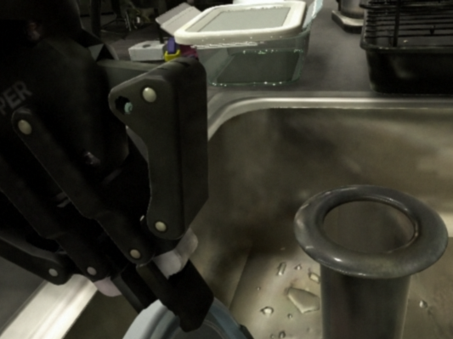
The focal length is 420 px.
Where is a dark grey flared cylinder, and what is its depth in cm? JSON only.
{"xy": [338, 221], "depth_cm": 26.1}
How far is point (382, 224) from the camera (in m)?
0.261
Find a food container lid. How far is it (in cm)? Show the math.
Pixel: (201, 28)
Opposite edges: (160, 27), (311, 19)
Apparent size = sqrt((311 - 160)**2 + (27 - 19)**2) = 151 px
Physical size ~ 15.7 cm
Depth = focal length * physical size / apparent size = 420 * 15.7 / 151 = 43.7 cm
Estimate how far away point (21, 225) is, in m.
0.191
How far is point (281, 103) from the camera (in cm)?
40.6
